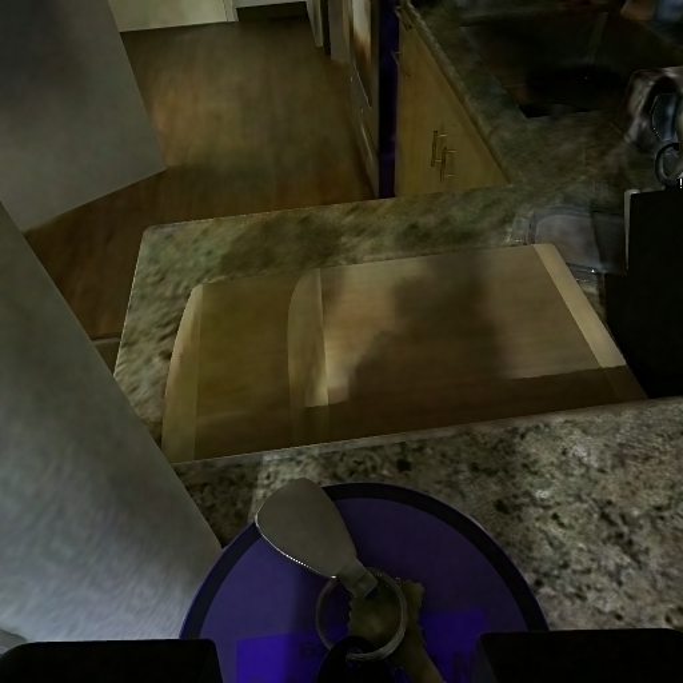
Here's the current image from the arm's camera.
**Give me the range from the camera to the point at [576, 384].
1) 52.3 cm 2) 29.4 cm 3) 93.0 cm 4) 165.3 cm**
1

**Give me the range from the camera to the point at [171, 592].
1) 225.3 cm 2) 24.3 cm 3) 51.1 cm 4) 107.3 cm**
2

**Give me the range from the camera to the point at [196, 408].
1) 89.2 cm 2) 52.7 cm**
2

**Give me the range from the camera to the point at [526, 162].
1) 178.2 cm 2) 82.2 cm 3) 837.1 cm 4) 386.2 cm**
2

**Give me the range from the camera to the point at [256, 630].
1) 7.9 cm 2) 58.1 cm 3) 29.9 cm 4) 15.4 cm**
4

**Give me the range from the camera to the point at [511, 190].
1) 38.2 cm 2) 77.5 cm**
2

